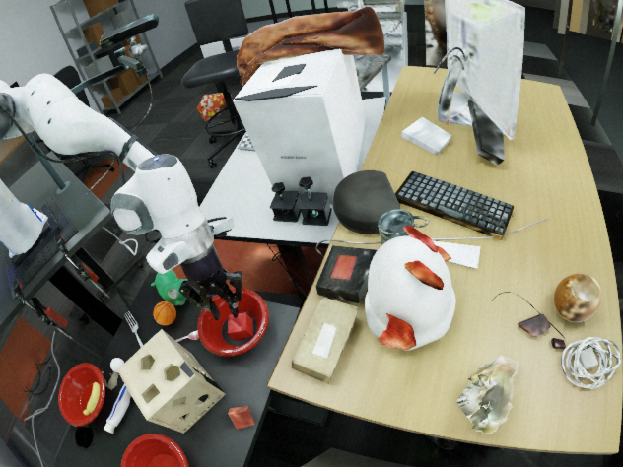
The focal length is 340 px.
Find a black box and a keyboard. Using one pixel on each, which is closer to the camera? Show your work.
Black box: at (344, 281), depth ≈ 73.3 cm
Keyboard: at (414, 187), depth ≈ 92.7 cm
Compare the depths: 73.3 < 92.7
Closer to the camera: black box
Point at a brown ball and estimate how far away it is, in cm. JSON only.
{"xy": [585, 293], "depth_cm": 55.4}
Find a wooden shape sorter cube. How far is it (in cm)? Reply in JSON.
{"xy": [167, 397], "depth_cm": 53.5}
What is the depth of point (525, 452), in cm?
95.5
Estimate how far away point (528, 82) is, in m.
1.319
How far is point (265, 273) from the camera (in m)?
1.777
